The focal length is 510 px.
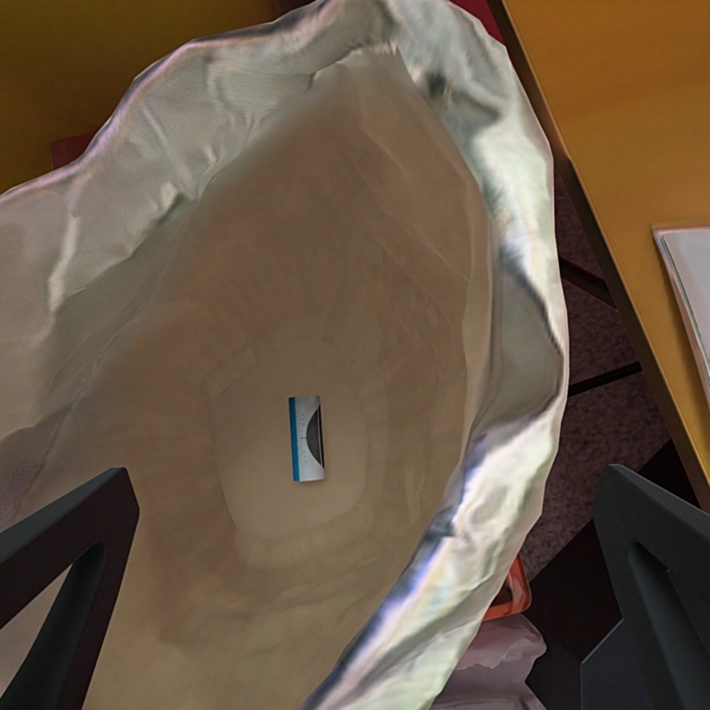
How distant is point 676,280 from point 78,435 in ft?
1.400

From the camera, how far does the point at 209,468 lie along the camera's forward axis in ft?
2.498

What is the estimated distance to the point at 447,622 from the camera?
0.169 meters

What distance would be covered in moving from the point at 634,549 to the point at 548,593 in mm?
701

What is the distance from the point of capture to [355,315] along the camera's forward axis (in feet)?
2.489

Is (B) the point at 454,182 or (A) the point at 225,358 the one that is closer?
(B) the point at 454,182

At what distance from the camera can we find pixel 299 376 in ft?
2.668

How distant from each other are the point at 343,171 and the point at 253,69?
186mm

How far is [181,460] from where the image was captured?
62.7cm

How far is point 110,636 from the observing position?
39.5 centimetres

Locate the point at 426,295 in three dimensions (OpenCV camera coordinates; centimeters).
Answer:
(6.5, -5.3, 45.8)

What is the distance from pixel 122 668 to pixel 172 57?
0.412m

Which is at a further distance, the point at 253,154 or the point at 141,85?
the point at 253,154

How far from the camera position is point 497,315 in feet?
0.571

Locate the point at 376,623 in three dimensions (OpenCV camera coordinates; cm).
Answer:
(0.7, 9.1, 17.3)

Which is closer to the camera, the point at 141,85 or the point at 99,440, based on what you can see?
the point at 141,85

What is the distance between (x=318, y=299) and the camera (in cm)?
75.6
